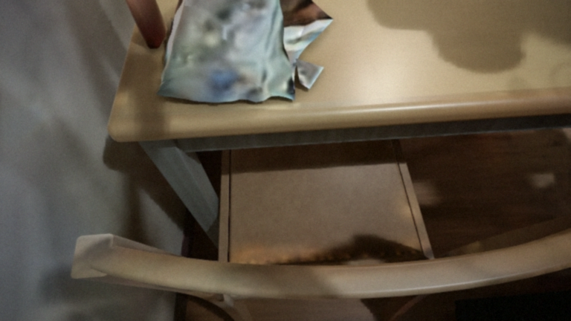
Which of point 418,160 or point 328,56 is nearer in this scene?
point 328,56

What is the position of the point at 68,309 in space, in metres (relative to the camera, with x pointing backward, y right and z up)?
(-0.496, -0.328, -0.225)

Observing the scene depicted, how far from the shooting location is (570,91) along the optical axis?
17.53 inches

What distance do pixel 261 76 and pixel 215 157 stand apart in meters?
0.933

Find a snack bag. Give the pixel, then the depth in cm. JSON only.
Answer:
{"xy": [224, 35], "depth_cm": 38.2}

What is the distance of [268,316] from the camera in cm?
101.6

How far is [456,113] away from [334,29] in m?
0.224

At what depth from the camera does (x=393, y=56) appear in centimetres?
48.8

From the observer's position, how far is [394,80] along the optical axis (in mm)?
464

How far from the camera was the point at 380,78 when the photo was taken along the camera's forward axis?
46.6 centimetres

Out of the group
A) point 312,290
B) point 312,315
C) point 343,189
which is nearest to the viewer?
point 312,290

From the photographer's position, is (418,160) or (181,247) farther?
(418,160)

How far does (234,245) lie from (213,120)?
0.337 m

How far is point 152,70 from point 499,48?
516 millimetres

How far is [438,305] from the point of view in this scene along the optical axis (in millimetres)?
1020

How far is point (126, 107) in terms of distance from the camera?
45.2cm

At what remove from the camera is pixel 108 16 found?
659 mm

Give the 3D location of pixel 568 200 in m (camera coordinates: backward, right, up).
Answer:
(-1.182, 1.015, -0.143)
